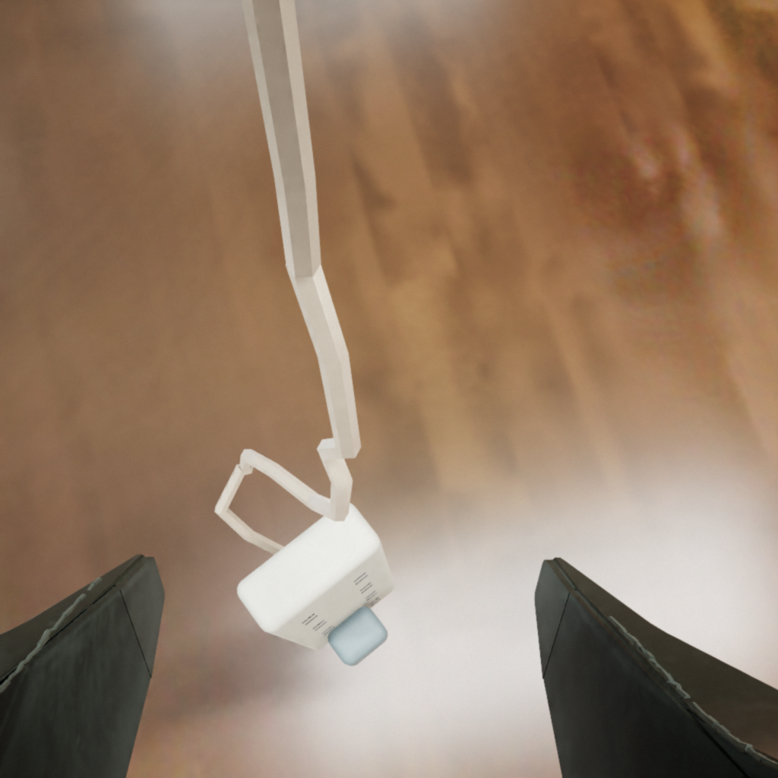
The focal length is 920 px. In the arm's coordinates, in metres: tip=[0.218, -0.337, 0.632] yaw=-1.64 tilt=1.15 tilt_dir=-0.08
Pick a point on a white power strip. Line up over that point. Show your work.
White power strip: at (284, 602)
Spot straight below the gripper: (344, 707)
Gap right in the image ≈ -0.029 m
Gap up in the image ≈ 0.035 m
Image right, in the arm's axes = (cos(yaw), sin(yaw)) = (cos(-1.64), sin(-1.64)) = (-0.069, -0.998)
Image up, in the arm's axes = (-sin(yaw), cos(yaw)) = (0.998, -0.069)
Move = gap right * image right + gap up * image up = -0.029 * (-0.069, -0.998) + 0.035 * (0.998, -0.069) = (0.037, 0.027) m
New position = tip + move = (0.218, -0.337) + (0.037, 0.027) = (0.255, -0.310) m
Distance to move = sqrt(0.037^2 + 0.027^2) = 0.046 m
Lined up before moving (within 0.02 m)? 0.046 >= 0.02, so no
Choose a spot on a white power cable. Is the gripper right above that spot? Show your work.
White power cable: at (268, 51)
Spot straight below the gripper: (344, 707)
Gap right in the image ≈ -0.012 m
Gap up in the image ≈ 0.052 m
Image right, in the arm's axes = (cos(yaw), sin(yaw)) = (cos(-1.64), sin(-1.64)) = (-0.069, -0.998)
Image up, in the arm's axes = (-sin(yaw), cos(yaw)) = (0.998, -0.069)
Move = gap right * image right + gap up * image up = -0.012 * (-0.069, -0.998) + 0.052 * (0.998, -0.069) = (0.053, 0.008) m
New position = tip + move = (0.218, -0.337) + (0.053, 0.008) = (0.271, -0.329) m
Distance to move = sqrt(0.053^2 + 0.008^2) = 0.054 m
Lined up (within 0.02 m)? 0.054 >= 0.02, so no
